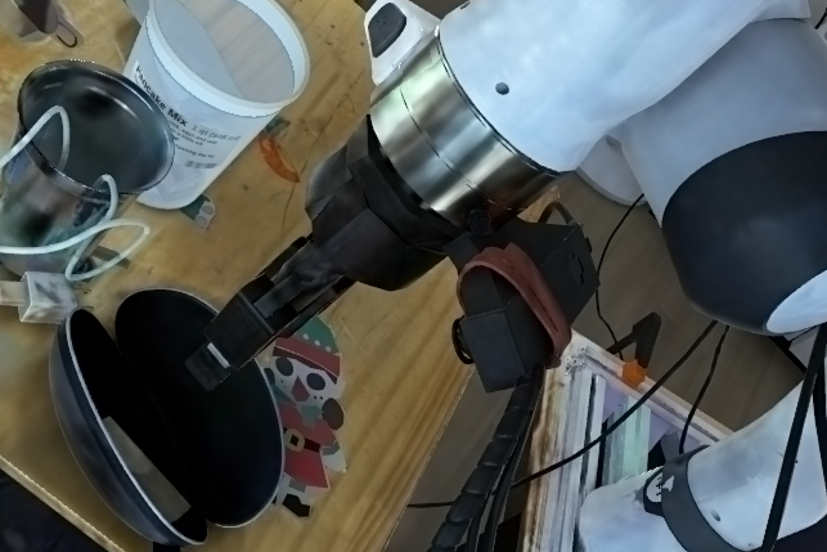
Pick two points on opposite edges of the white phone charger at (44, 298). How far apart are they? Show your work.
Actual size ≈ 3.2 cm
Opposite edges: (43, 322), (46, 273)
Size in pixels = √((46 - 43)² + (322 - 273)²) = 49 px
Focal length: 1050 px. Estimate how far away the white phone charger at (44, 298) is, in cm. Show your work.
Distance from the camera = focal length × actual size / size in pixels = 1050 × 3.2 / 49 = 68.6 cm
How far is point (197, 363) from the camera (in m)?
0.58
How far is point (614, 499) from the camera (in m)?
1.14
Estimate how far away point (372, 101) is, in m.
0.47
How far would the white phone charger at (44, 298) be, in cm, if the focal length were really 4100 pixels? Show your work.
Distance from the camera = focal length × actual size / size in pixels = 4100 × 3.2 / 49 = 267.8 cm
